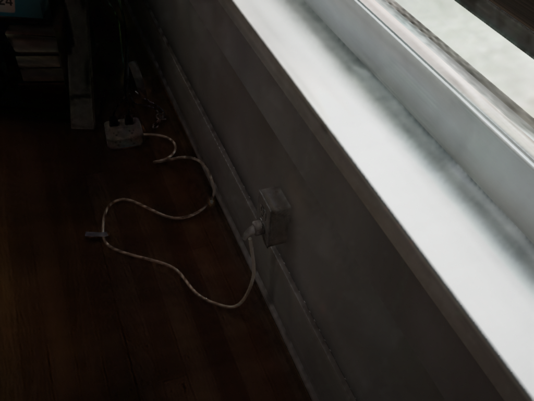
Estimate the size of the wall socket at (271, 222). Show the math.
Physical size ≈ 12.2 cm
Edges: (270, 246), (275, 186)
Size in pixels = √((275 - 270)² + (246 - 186)²) = 60 px
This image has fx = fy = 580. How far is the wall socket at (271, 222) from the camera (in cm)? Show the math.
Distance = focal length · physical size / size in pixels = 580 · 12.2 / 60 = 117.9 cm
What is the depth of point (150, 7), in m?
2.007
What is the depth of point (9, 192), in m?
1.559
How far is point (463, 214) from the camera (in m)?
0.477
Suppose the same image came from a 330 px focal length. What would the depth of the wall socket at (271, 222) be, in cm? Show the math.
Distance = focal length · physical size / size in pixels = 330 · 12.2 / 60 = 67.1 cm
